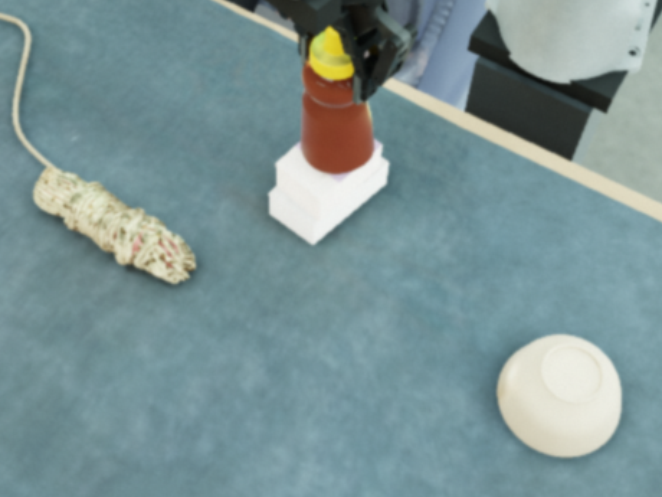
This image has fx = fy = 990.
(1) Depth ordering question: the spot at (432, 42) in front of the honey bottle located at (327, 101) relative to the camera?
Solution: No.
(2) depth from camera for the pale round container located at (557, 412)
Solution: 84.4cm.
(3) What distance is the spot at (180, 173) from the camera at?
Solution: 101.5cm.
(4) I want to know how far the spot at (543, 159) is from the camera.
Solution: 104.3cm.
